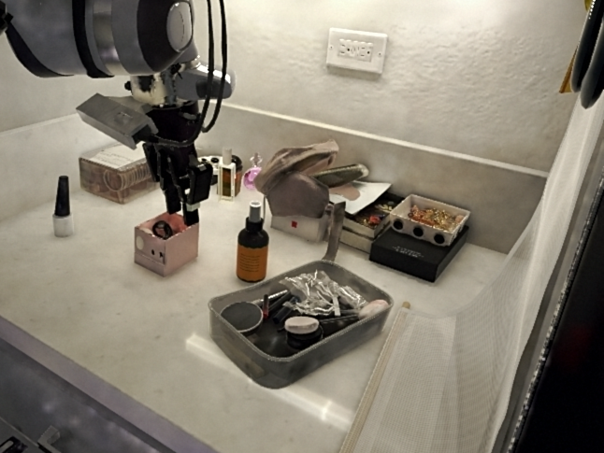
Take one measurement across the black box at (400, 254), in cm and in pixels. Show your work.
Real span ≈ 15.6 cm
Opposite edges: (369, 255), (457, 253)
Apparent span = √((457 − 369)² + (255 − 253)²) = 88 px
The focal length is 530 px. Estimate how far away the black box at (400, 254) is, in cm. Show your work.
Depth = focal length × real span ÷ apparent span = 530 × 15.6 ÷ 88 = 94.0 cm
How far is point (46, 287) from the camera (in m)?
0.780
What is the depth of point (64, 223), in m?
0.903
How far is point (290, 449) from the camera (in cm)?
54.3
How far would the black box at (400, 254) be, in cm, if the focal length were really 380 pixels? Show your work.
Depth = focal length × real span ÷ apparent span = 380 × 15.6 ÷ 88 = 67.4 cm
